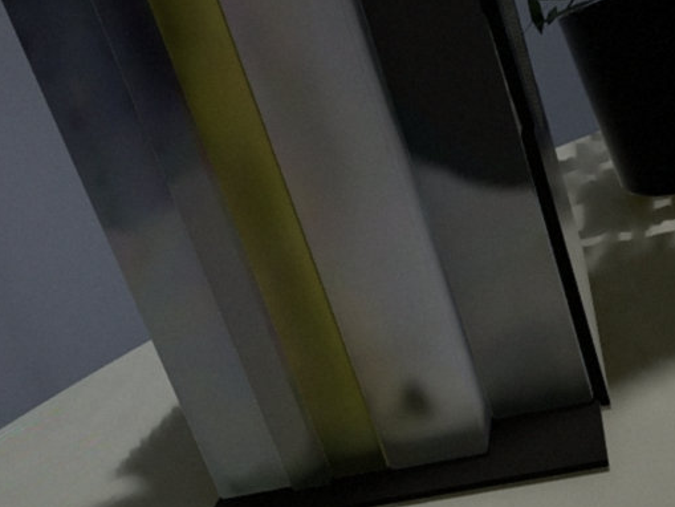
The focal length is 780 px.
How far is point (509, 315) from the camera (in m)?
0.16
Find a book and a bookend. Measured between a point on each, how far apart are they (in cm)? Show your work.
Book: at (257, 213), depth: about 15.7 cm
Bookend: at (562, 239), depth: about 15.7 cm
Difference in the image plane: about 6.1 cm
Depth difference = 15.7 - 15.7 = 0.0 cm
Straight-line distance = sqrt(difference in the image plane^2 + depth difference^2) = sqrt(6.1^2 + 0.0^2) = 6.1 cm
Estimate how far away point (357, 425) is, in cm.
16.8
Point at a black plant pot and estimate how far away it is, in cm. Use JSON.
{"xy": [665, 84], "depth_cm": 27.4}
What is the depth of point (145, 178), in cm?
16.2
